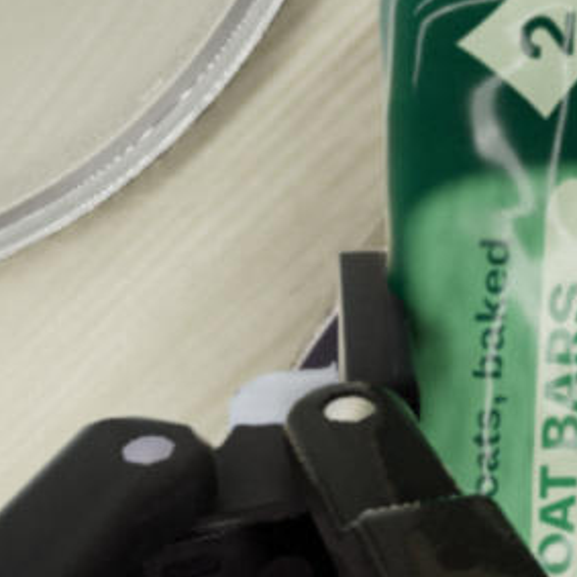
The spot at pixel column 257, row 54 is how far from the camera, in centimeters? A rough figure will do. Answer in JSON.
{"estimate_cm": 29}

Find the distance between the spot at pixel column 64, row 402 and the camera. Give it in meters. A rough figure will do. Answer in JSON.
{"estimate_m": 0.32}

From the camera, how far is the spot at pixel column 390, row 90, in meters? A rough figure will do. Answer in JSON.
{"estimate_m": 0.14}

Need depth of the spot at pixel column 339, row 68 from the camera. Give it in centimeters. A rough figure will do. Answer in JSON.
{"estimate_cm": 29}

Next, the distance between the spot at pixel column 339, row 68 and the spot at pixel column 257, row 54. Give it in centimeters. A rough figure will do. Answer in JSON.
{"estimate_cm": 2}

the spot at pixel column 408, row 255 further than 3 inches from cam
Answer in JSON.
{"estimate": true}

